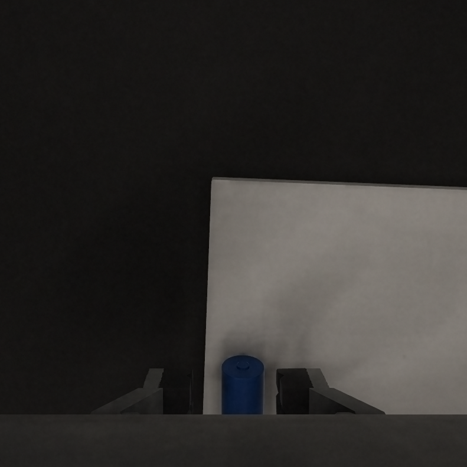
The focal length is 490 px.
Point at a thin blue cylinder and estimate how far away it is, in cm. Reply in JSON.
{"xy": [247, 369], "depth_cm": 16.9}
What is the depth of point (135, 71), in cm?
16.7
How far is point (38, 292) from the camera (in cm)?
18.2
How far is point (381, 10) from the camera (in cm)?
16.3
